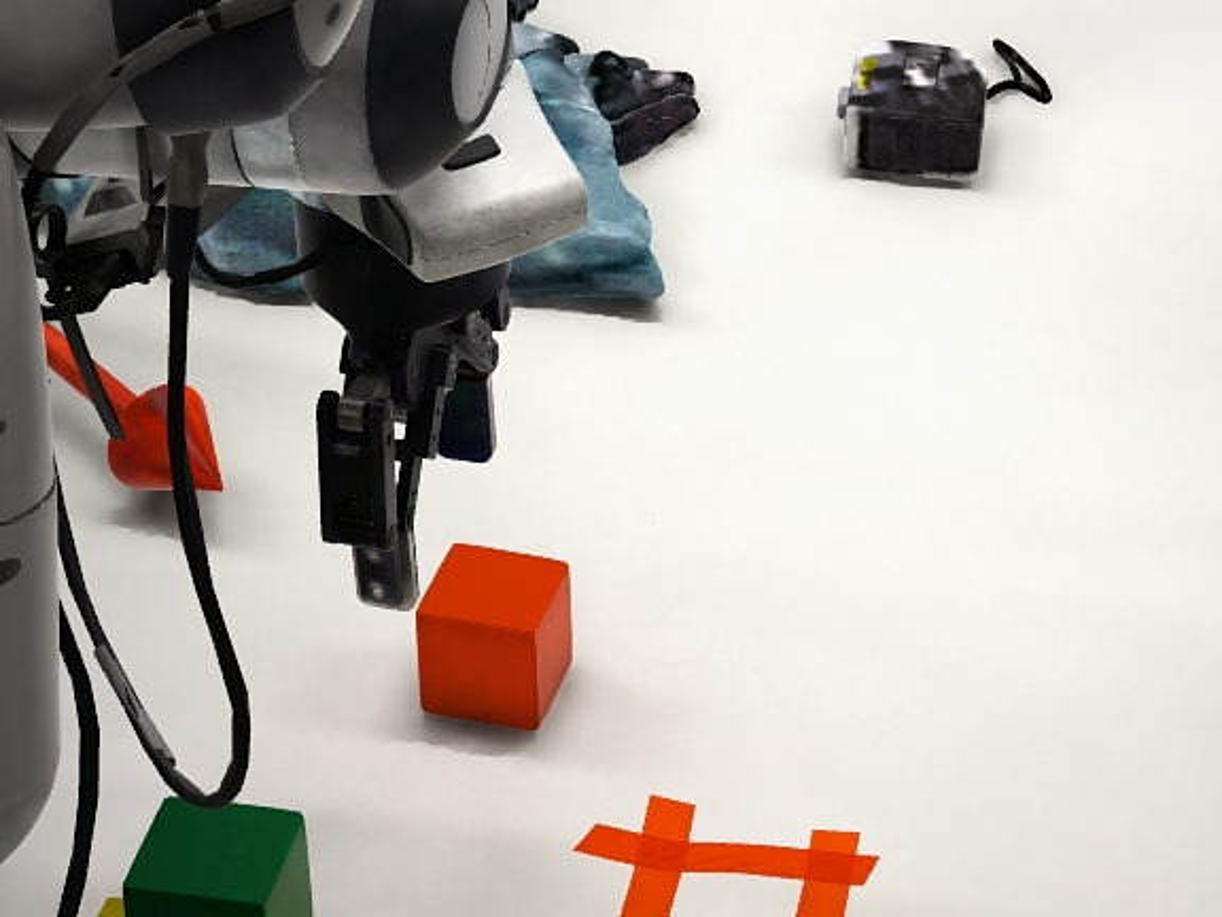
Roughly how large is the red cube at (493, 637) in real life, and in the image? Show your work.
Physical span: about 7.0 cm
Edges: (479, 723), (508, 549)
Apparent span = sqrt((508 - 479)^2 + (723 - 549)^2) = 176 px
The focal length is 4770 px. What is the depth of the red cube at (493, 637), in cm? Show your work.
Distance = focal length * physical span / apparent span = 4770 * 7.0 / 176 = 189.7 cm
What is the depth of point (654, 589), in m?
1.958
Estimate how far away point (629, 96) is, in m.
2.240
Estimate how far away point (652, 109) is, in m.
2.235
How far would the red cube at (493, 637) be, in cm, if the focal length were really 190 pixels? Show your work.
Distance = focal length * physical span / apparent span = 190 * 7.0 / 176 = 7.6 cm
